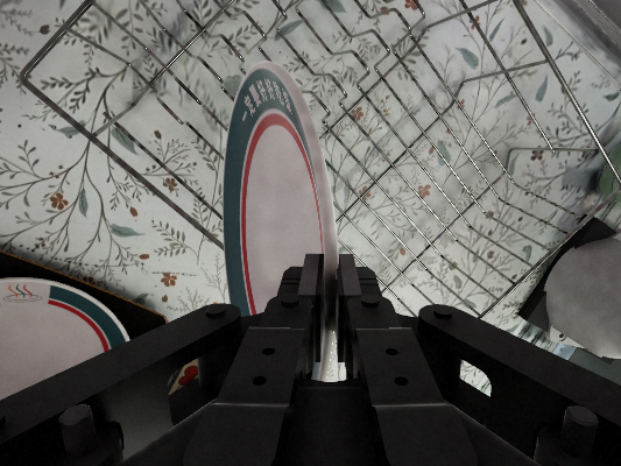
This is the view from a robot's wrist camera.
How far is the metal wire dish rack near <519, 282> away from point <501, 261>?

139 mm

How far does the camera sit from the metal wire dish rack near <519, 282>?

443 mm

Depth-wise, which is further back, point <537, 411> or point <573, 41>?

Point <573, 41>

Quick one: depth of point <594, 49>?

513 mm

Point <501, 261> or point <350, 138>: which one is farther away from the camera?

Point <501, 261>

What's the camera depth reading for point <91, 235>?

453 mm

